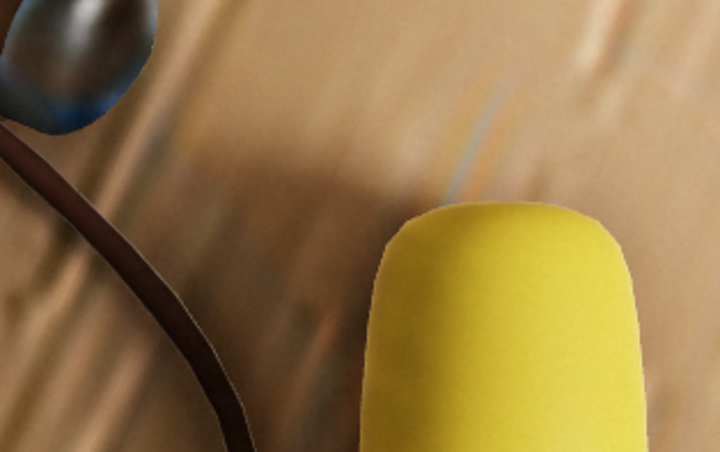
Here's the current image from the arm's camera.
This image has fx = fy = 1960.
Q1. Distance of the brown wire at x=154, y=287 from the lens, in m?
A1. 0.219 m.

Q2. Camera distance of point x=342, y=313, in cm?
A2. 22.3 cm.

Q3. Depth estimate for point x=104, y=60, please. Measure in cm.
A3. 22.0 cm.

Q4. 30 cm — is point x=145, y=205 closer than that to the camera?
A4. Yes.

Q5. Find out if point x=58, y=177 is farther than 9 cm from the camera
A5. Yes.

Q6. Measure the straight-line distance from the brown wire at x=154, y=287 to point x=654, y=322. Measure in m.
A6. 0.057 m.

